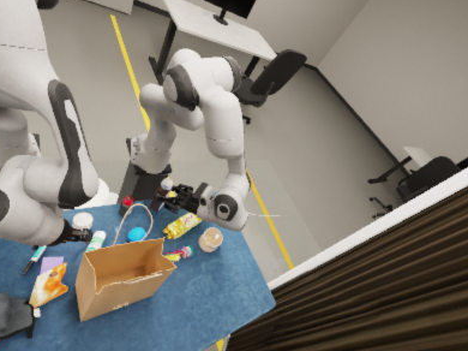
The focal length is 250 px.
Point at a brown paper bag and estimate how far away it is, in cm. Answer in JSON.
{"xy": [99, 275], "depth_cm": 80.6}
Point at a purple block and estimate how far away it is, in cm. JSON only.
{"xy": [52, 261], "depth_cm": 75.1}
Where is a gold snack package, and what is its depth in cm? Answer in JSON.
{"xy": [172, 228], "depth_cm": 100.3}
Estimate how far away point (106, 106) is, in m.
2.281
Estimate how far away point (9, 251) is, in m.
0.755
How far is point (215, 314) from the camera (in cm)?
94.2
